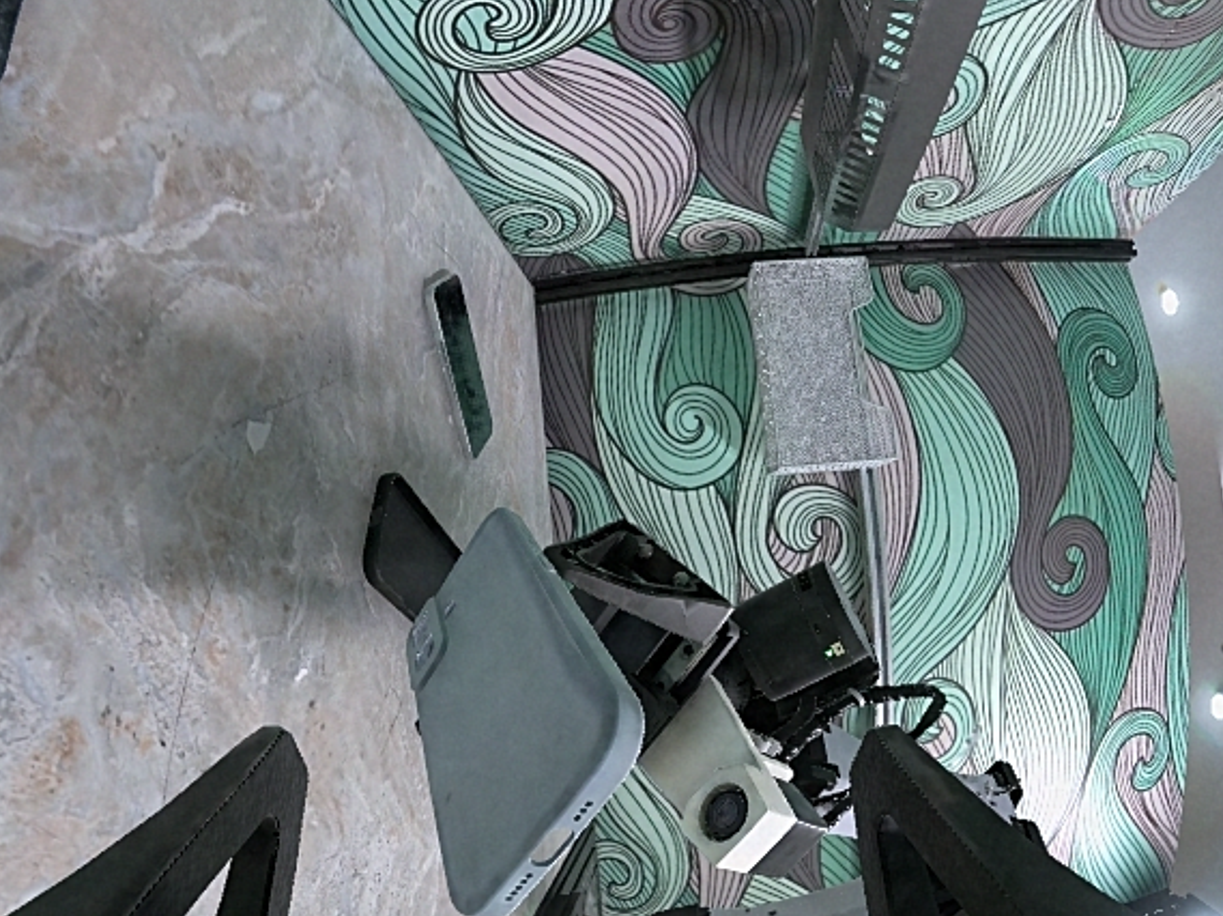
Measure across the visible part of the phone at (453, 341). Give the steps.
True size ≈ 14.6 cm
Endpoints: (440, 279), (479, 453)
Apparent size = √((479 − 440)² + (453 − 279)²) = 178 px
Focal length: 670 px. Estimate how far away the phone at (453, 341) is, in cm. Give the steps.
Depth = focal length × true size / apparent size = 670 × 14.6 / 178 = 55.0 cm
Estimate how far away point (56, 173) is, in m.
0.157
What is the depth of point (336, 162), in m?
0.352
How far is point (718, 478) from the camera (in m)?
0.859
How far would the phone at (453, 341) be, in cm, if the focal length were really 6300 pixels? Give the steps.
Depth = focal length × true size / apparent size = 6300 × 14.6 / 178 = 516.7 cm
